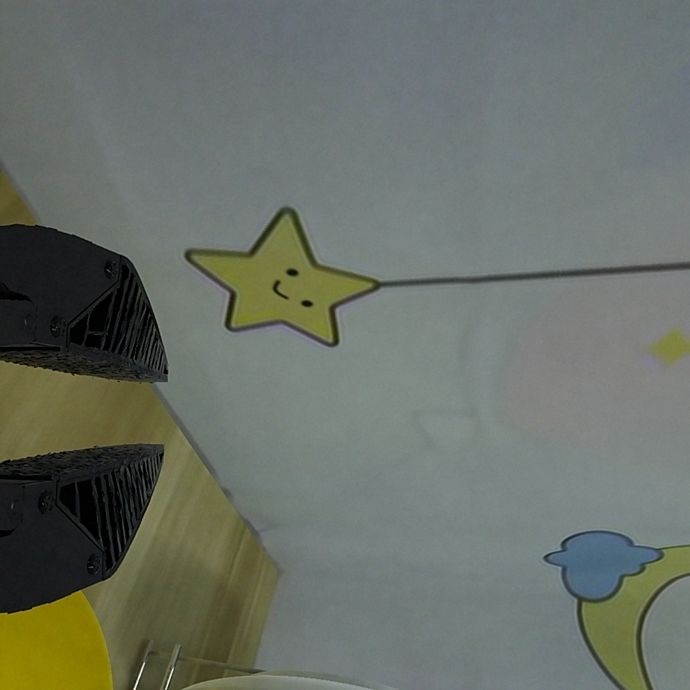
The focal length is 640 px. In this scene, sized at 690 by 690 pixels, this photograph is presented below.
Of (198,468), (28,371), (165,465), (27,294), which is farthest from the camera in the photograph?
(198,468)

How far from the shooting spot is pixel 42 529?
0.124 metres

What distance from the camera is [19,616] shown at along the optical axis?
0.860 feet

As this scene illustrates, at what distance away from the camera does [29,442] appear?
0.935 feet

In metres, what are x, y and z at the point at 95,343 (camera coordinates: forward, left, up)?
(0.145, 0.057, 0.000)

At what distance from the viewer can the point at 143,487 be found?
17.1 centimetres

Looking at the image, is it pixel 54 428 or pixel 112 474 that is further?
pixel 54 428

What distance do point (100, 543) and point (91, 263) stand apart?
63 millimetres

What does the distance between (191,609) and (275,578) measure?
0.432 feet

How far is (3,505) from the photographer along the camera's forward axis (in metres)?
0.113

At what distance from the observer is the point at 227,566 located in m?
0.453

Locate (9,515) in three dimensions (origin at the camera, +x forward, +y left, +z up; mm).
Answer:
(115, 60, -31)

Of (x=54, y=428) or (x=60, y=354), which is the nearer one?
(x=60, y=354)

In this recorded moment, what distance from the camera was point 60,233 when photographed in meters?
0.130

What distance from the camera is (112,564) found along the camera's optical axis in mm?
150

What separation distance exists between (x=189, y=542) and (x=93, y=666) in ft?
0.389
